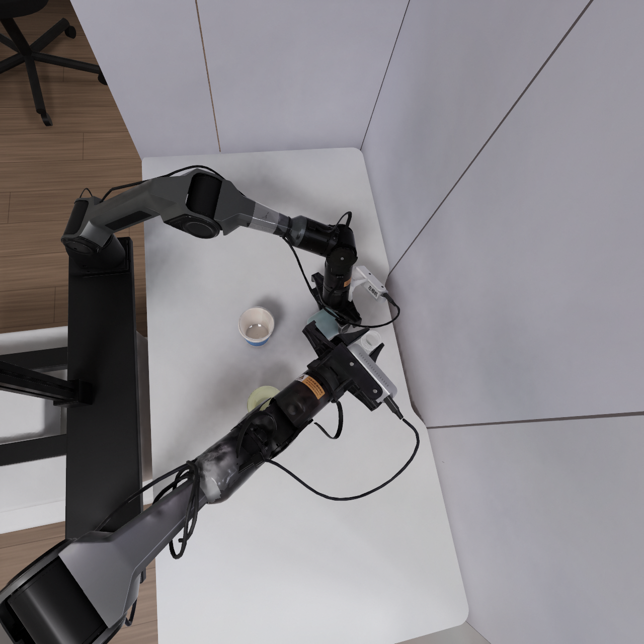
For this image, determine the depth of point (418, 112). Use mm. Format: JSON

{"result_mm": 754}

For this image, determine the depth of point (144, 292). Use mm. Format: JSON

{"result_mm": 1652}

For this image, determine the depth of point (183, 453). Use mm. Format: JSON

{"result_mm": 799}

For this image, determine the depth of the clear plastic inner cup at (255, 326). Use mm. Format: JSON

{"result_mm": 898}

